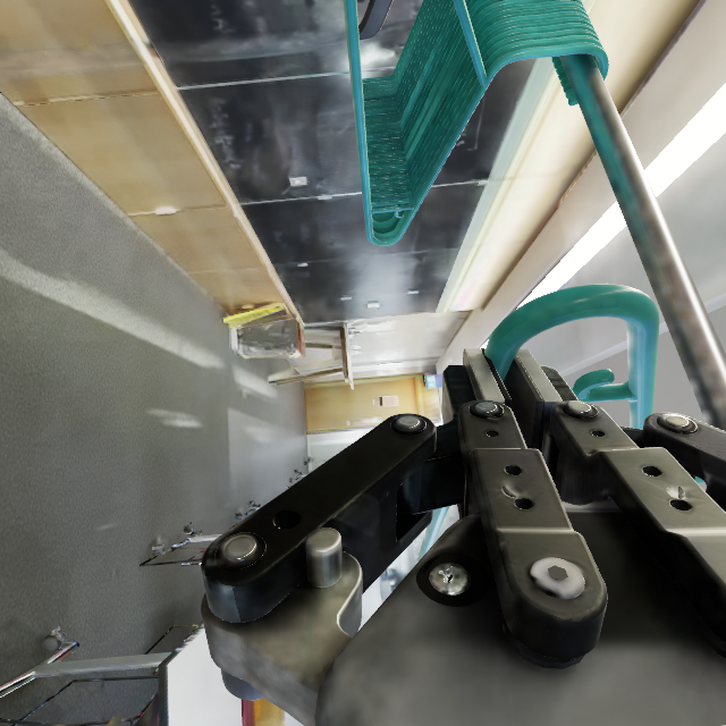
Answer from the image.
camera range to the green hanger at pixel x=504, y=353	0.147m
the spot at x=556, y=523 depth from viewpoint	0.079m
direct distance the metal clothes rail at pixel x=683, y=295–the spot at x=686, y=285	0.009m
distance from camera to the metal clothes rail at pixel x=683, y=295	0.369m
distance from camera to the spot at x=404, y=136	0.677m
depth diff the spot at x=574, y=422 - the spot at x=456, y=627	0.046m
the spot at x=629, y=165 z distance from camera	0.427m
